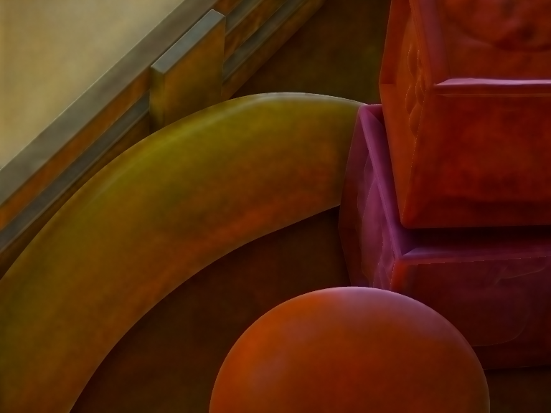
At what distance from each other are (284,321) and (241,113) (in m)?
0.090

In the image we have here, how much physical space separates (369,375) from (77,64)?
0.655 feet

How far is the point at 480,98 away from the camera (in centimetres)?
46.4

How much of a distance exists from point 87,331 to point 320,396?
0.264 feet

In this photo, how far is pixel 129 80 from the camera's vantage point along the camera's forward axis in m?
0.529

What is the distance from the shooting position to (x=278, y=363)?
1.496 ft

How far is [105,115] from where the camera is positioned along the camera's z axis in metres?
0.524

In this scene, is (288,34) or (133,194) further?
(288,34)

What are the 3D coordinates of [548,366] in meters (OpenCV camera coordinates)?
(0.078, 0.046, 0.536)

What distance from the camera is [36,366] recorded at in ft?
1.606

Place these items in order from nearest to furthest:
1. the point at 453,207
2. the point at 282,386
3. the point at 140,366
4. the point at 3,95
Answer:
the point at 282,386 → the point at 453,207 → the point at 140,366 → the point at 3,95

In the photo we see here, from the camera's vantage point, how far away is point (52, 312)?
0.495 meters

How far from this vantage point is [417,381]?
452 mm

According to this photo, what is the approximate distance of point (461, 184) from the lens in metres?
0.490

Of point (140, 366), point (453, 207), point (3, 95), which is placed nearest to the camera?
point (453, 207)

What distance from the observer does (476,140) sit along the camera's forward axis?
475 millimetres

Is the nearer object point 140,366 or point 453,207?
point 453,207

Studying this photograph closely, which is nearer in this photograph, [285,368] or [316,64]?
[285,368]

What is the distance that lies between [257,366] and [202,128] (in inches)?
3.69

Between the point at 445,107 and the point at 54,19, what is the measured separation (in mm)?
196

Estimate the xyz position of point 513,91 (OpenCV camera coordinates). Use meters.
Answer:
(0.058, -0.028, 0.457)

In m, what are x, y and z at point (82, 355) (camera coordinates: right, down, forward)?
(-0.051, 0.040, 0.499)
